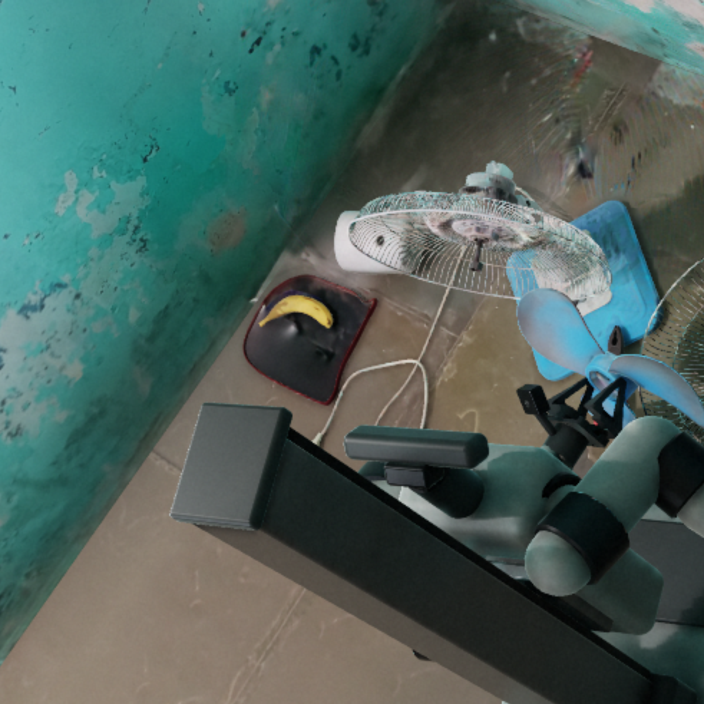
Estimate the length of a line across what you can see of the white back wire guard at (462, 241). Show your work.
Physical size ≈ 40.6 cm
Opposite edges: (352, 219), (610, 271)
Size in pixels = sqrt((610 - 352)^2 + (271 - 219)^2) = 263 px
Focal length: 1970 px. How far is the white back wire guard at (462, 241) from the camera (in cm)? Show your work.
Depth = focal length * physical size / size in pixels = 1970 * 40.6 / 263 = 304.1 cm
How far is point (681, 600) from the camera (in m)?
2.783
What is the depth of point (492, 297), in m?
3.405
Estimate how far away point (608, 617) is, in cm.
253.6
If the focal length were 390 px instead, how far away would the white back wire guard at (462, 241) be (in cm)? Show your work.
Depth = focal length * physical size / size in pixels = 390 * 40.6 / 263 = 60.2 cm
